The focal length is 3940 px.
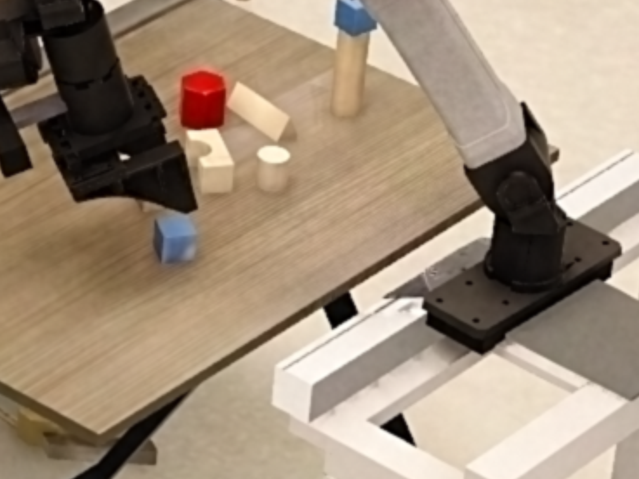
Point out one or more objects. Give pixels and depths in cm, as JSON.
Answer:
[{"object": "blue cube", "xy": [167, 236], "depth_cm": 338.0}, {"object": "red hexagonal prism", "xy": [210, 87], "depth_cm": 357.2}, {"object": "wooden block", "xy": [219, 169], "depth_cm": 348.4}]

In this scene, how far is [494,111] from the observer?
3.279m

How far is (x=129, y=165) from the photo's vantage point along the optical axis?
10.770 feet

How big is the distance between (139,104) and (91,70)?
7.6 cm

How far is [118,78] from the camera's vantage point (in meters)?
3.270

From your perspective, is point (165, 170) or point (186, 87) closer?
point (165, 170)

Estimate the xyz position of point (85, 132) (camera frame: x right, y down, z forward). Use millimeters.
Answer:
(-195, -89, 3286)

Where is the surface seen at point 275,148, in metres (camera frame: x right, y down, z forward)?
(-0.039, -0.081, 3.513)

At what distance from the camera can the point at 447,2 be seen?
324.9 centimetres

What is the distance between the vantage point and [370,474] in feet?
10.729

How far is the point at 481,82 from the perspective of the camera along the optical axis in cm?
326.7

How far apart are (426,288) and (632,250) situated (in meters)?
0.257

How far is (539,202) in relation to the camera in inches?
130.17

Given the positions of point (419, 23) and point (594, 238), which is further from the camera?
point (594, 238)

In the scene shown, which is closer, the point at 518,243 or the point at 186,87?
the point at 518,243

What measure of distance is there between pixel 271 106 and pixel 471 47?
1.211 feet

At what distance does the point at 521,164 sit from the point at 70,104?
380 mm

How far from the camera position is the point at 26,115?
327.6 cm
